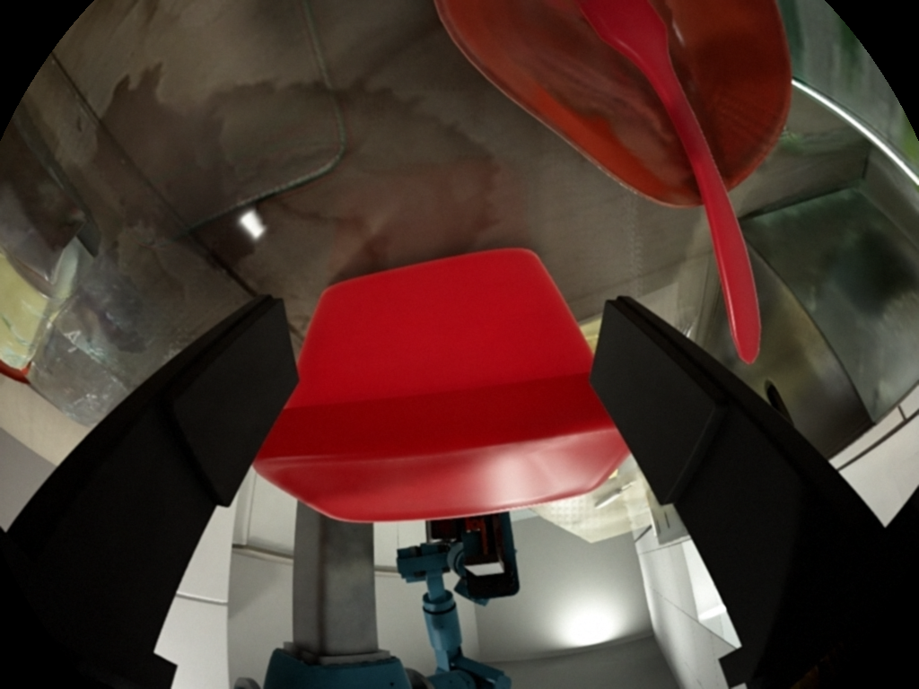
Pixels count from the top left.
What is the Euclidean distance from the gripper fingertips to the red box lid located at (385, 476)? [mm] Around 81 mm to the red box lid located at (385, 476).
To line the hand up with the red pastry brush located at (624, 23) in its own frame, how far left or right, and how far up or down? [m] To line the gripper up with the red pastry brush located at (624, 23) in its own frame, it should move 0.067 m right and 0.105 m up.
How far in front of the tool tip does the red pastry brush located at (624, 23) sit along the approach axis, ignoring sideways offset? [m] 0.053 m more.
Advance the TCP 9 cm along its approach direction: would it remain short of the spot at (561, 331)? No
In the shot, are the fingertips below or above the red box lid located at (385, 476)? In the shot, the fingertips are above the red box lid located at (385, 476).
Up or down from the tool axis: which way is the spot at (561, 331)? For pointing at the spot at (561, 331), the required vertical shift in the gripper's frame is down.
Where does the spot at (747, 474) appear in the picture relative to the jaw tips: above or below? In the picture, the spot at (747, 474) is below the jaw tips.
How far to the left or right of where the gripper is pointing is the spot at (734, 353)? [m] Best guess: 0.251 m right.
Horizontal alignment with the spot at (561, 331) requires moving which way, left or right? right
